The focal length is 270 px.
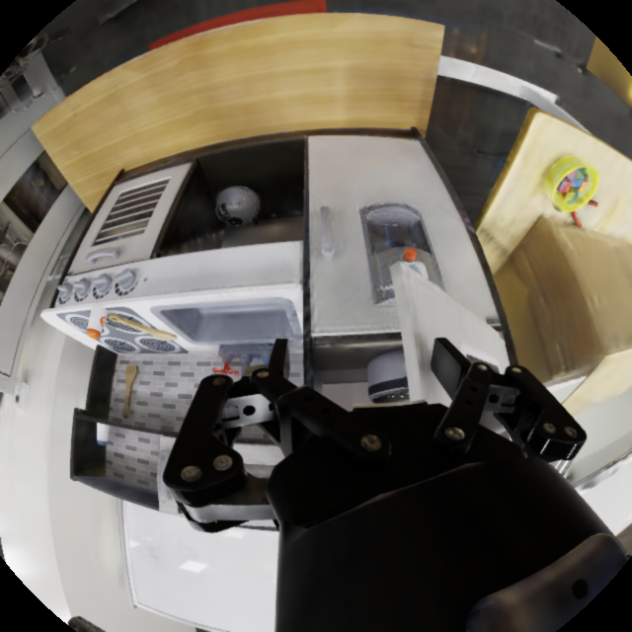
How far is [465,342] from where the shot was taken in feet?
0.70

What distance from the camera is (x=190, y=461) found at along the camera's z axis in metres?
0.06

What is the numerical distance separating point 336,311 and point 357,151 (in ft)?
1.32

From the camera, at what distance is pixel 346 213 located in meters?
0.43

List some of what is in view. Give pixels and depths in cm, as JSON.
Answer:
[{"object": "yellow dish", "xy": [577, 203], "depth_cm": 33.2}, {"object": "oven door", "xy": [128, 218], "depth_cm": 52.9}, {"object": "sink basin", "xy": [238, 312], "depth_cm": 57.0}, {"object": "grey kettle", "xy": [226, 200], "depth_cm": 65.9}]

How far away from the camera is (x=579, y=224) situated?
40.0 cm

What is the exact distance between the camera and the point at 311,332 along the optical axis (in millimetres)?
343

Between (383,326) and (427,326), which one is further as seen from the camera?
(383,326)

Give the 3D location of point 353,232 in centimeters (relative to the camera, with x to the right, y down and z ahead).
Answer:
(5.8, -13.1, 41.4)

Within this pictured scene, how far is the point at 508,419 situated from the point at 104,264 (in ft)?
2.22

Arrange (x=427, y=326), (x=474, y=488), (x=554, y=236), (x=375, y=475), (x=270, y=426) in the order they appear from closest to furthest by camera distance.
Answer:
(x=474, y=488) → (x=375, y=475) → (x=270, y=426) → (x=427, y=326) → (x=554, y=236)

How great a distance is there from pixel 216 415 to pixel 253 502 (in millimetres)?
33

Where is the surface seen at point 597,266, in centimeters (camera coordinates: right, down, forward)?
(61.9, -10.9, 36.3)

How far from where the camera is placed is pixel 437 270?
1.235 feet

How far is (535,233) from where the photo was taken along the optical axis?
1.471ft

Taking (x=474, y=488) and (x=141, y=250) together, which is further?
(x=141, y=250)

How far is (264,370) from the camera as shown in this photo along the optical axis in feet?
0.36

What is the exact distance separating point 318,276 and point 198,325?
0.33m
